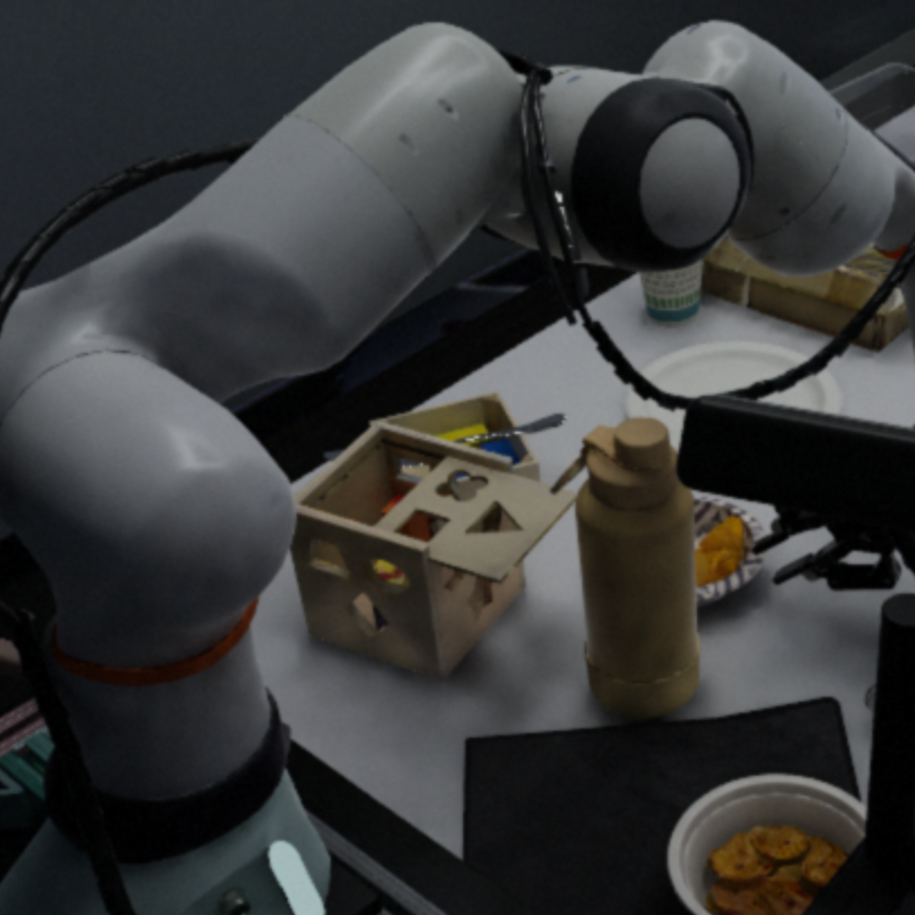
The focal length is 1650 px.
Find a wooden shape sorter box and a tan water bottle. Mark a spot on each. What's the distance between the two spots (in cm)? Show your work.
Wooden shape sorter box: pixel (457, 563), depth ≈ 130.7 cm
Tan water bottle: pixel (621, 599), depth ≈ 126.5 cm
Difference in the image plane ≈ 13.4 cm
Depth difference = 130.7 - 126.5 = 4.2 cm
Distance = √(difference in the image plane² + depth difference²) = √(13.4² + 4.2²) = 14.0 cm
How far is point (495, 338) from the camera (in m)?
3.25
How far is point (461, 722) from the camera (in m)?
1.35
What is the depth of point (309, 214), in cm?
81.9
